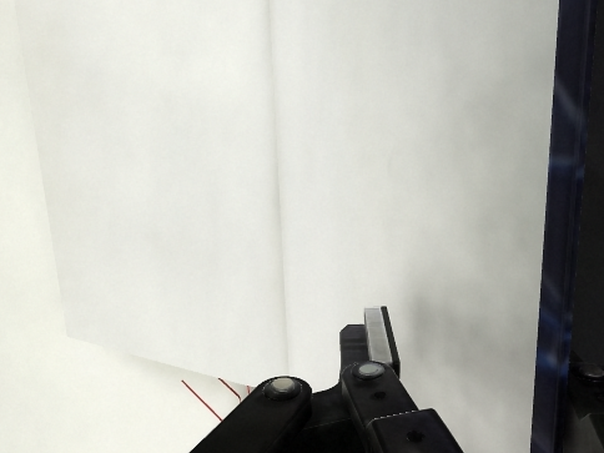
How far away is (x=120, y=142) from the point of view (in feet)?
1.120

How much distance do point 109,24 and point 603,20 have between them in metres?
0.263

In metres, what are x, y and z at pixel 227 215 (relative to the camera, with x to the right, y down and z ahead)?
(-0.041, -0.006, 0.313)

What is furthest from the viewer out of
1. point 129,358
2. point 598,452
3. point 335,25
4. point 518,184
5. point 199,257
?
point 129,358

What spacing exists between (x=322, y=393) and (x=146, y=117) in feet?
0.805

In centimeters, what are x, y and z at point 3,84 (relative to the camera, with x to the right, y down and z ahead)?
(-23.3, -11.2, 45.0)

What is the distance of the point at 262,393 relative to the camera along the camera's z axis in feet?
0.369

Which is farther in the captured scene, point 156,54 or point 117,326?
point 117,326

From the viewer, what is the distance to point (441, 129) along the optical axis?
0.137 m

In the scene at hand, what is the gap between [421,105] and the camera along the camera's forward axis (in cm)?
14.5

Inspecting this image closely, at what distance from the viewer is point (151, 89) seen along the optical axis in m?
0.318

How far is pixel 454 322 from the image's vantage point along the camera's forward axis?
0.468 ft

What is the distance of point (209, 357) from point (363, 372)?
246mm

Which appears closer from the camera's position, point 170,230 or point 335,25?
point 335,25

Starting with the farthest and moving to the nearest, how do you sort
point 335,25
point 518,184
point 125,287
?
point 125,287 → point 335,25 → point 518,184

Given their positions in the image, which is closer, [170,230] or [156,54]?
[156,54]

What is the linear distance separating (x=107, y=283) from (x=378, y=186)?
0.260 m

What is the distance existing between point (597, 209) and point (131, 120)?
262 millimetres

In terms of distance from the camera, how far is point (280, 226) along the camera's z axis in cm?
29.8

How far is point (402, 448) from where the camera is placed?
87mm

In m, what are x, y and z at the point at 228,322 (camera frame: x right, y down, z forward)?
(-0.043, 0.057, 0.333)

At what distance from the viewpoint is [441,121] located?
137mm

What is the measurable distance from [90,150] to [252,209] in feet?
0.406
